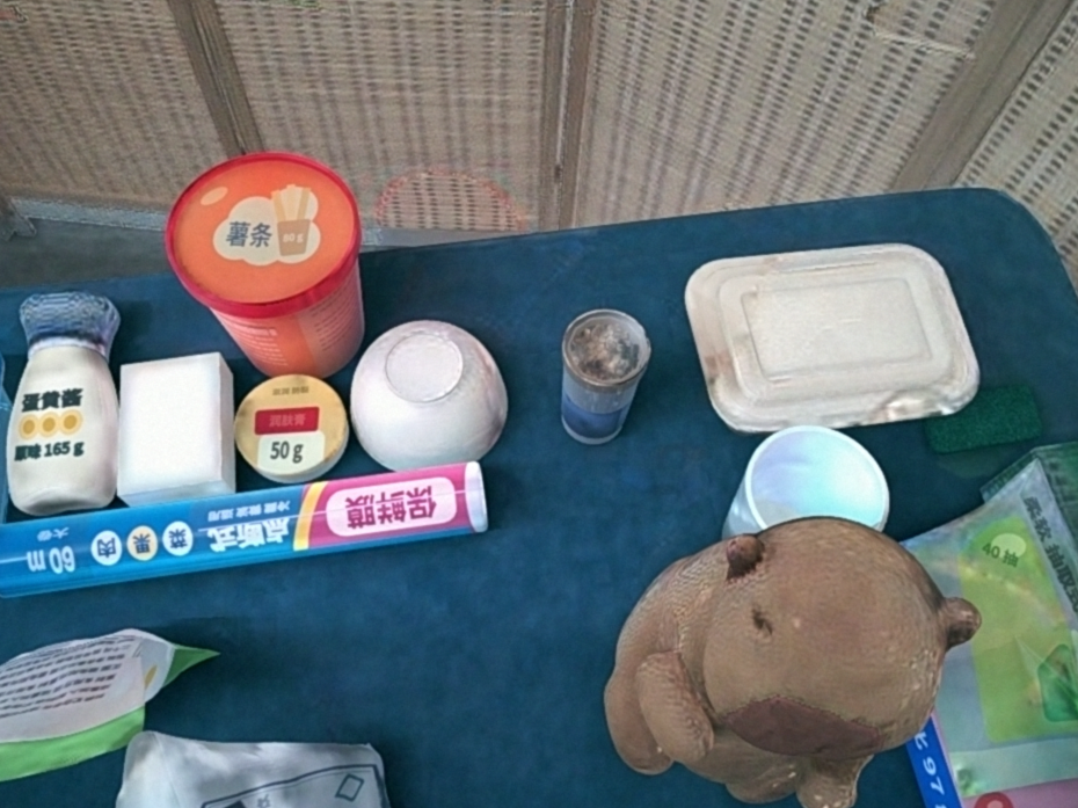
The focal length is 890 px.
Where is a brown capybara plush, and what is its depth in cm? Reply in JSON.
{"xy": [750, 661], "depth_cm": 37.5}
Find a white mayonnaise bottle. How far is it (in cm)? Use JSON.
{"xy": [81, 410], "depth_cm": 56.2}
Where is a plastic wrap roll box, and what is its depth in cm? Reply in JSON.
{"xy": [56, 543], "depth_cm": 52.4}
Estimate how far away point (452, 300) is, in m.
0.66
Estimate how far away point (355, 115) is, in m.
1.29
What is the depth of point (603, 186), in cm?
136.4
